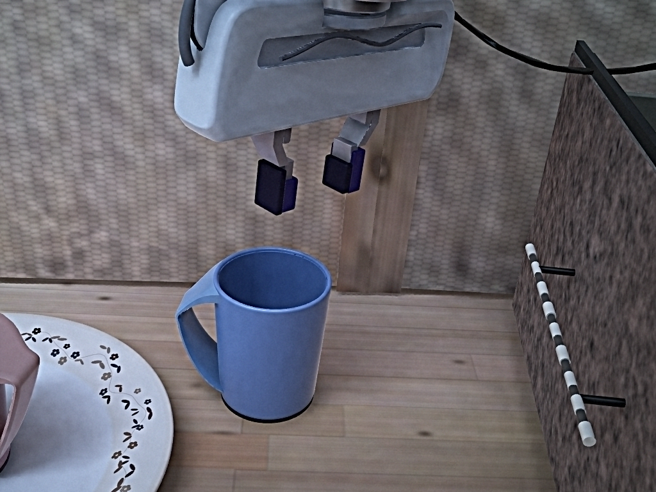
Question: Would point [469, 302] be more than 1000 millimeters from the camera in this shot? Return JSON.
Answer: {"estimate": false}

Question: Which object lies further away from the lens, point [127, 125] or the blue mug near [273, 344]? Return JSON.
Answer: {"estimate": "point [127, 125]"}

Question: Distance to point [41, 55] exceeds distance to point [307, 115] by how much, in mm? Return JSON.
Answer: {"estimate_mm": 117}

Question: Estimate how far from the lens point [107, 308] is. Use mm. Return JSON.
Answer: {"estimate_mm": 657}

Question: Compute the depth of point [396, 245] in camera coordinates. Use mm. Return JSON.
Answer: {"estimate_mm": 677}

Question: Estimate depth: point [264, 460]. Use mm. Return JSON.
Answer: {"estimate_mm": 525}

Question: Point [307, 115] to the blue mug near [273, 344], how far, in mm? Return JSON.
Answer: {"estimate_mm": 153}

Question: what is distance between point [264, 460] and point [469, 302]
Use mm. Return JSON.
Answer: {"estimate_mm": 265}

